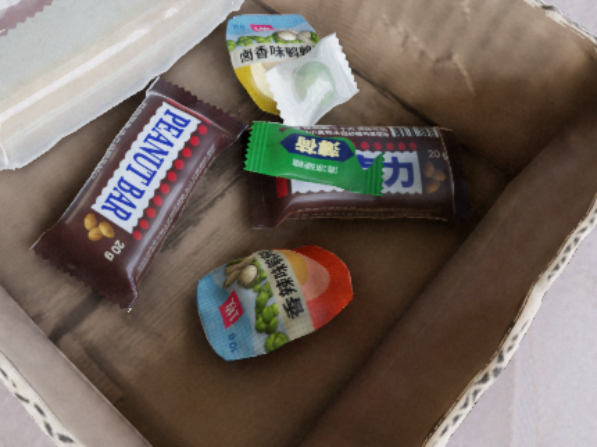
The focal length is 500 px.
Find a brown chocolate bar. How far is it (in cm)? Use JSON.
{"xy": [429, 158], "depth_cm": 17.4}
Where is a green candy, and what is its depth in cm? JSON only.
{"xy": [268, 157], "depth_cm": 16.8}
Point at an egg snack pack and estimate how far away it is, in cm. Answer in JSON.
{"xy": [268, 283], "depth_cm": 14.8}
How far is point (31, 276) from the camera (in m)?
0.16
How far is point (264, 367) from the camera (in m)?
0.15
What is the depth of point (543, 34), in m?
0.16
